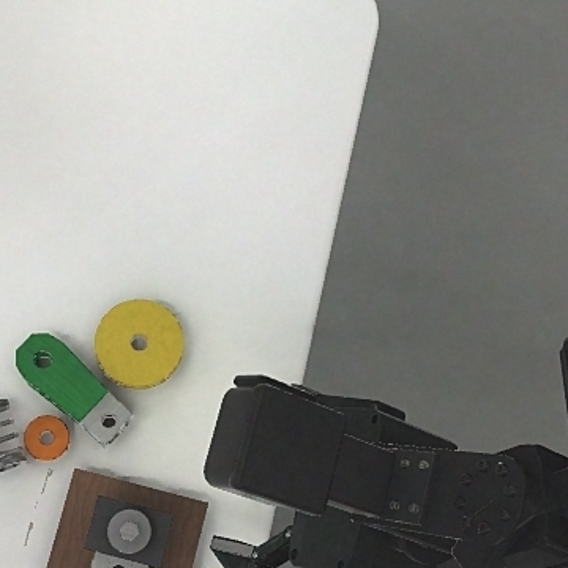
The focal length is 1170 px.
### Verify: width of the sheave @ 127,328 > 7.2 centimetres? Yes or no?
no

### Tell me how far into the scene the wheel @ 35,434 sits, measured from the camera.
approx. 71.6 centimetres

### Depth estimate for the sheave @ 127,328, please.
approx. 73.2 centimetres

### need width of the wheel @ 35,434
approx. 2.7 centimetres

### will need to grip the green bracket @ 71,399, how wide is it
approx. 3.0 centimetres

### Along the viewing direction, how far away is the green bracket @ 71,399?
approx. 70.8 centimetres

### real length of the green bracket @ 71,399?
approx. 8.2 centimetres

